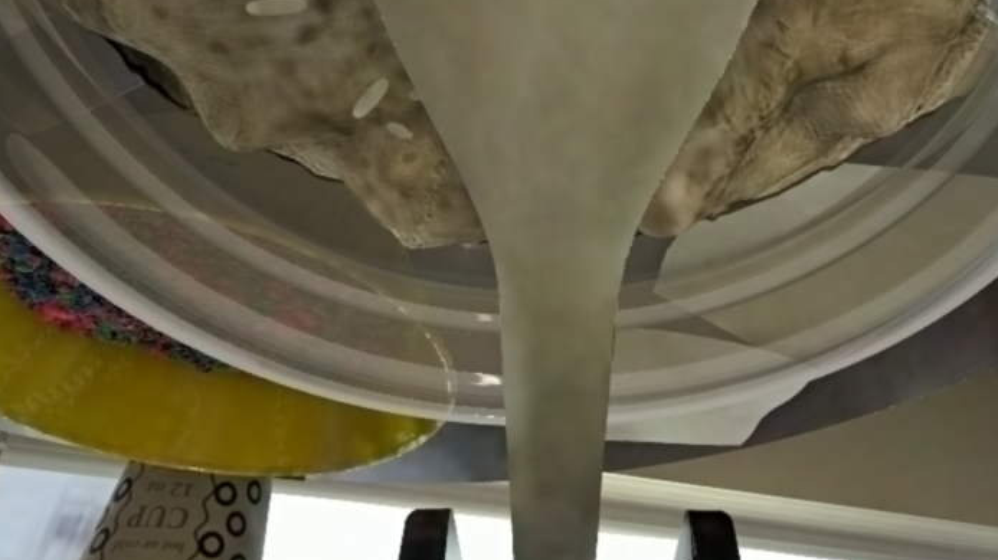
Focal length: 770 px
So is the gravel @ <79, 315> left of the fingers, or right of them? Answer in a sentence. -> Aligning the TCP with the gravel @ <79, 315> requires a shift to the left.
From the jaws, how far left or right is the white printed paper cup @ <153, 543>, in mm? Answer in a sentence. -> The side-to-side move that centers the gripper on the white printed paper cup @ <153, 543> is 176 mm left.
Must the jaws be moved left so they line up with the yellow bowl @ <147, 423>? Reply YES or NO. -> YES
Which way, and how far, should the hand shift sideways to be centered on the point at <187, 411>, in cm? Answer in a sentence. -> The horizontal offset in the image from the tool tip to the point at <187, 411> is 15.8 cm left.
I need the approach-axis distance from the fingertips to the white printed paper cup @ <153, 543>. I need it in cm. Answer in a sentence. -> Along the tool axis, the white printed paper cup @ <153, 543> sits beyond the tool tip by 11.1 cm.
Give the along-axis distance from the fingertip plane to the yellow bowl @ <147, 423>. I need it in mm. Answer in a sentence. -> The gripper's remaining advance to be level with the yellow bowl @ <147, 423> is 135 mm.
